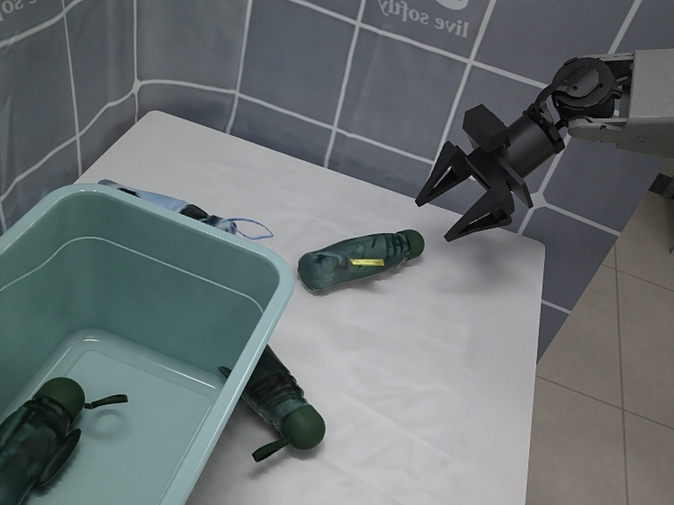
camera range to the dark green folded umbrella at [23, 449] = 22.0 inches.
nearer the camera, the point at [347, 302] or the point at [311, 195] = The point at [347, 302].
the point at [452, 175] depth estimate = 33.0 inches.
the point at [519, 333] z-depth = 34.2 inches.
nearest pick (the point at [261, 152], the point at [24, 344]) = The point at [24, 344].
